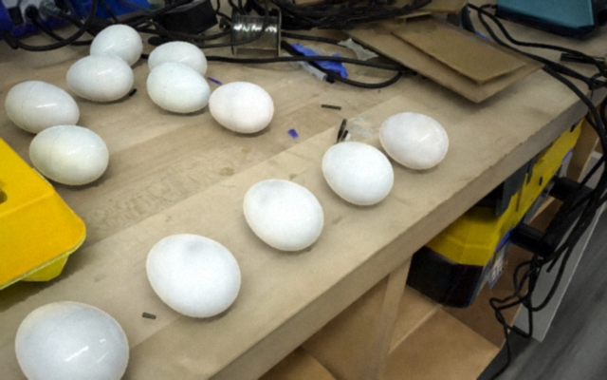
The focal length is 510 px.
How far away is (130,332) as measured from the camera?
0.296 m

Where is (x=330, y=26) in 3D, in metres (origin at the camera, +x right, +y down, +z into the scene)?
(0.034, -0.203, 0.635)

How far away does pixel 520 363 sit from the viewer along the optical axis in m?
1.379

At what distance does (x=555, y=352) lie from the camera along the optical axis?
1.410 metres

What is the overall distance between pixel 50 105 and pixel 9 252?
191 mm

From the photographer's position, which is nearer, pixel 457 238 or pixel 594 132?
pixel 457 238

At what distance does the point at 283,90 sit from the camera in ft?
1.796

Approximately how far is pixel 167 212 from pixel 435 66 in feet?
1.095

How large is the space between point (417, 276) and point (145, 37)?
479 millimetres

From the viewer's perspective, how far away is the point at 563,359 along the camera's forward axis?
4.575 ft

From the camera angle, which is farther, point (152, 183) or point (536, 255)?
point (536, 255)

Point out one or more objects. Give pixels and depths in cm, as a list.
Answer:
- white egg (184, 87): 47.0 cm

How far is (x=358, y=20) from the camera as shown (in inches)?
24.46

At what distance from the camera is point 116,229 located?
0.365 meters

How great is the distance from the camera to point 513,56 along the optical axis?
0.554 metres

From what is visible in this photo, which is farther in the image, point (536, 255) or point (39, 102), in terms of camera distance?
point (536, 255)

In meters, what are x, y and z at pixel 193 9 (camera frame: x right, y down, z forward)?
(-0.127, -0.209, 0.592)

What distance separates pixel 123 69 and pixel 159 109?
0.049 meters
